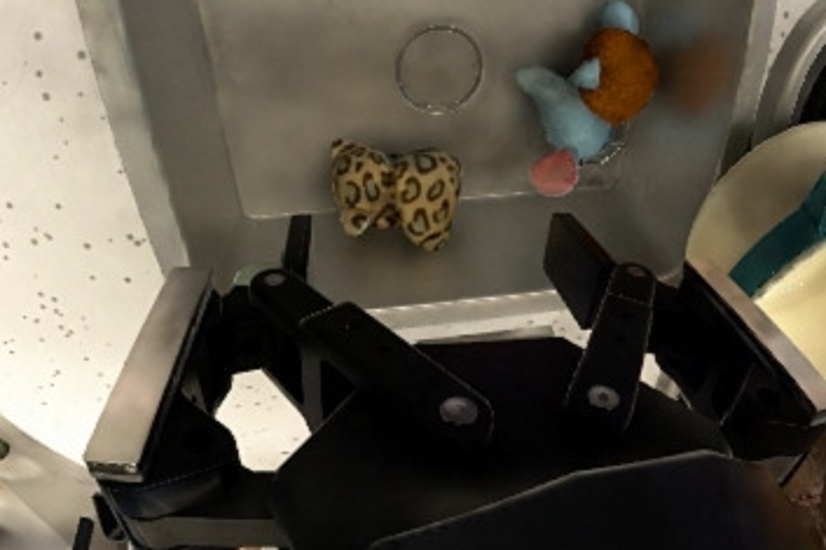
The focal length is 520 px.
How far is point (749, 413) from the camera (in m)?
0.075
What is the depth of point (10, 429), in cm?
129.1
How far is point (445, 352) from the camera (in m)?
0.099
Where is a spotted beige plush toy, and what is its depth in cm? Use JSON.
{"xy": [431, 188], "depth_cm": 22.3}
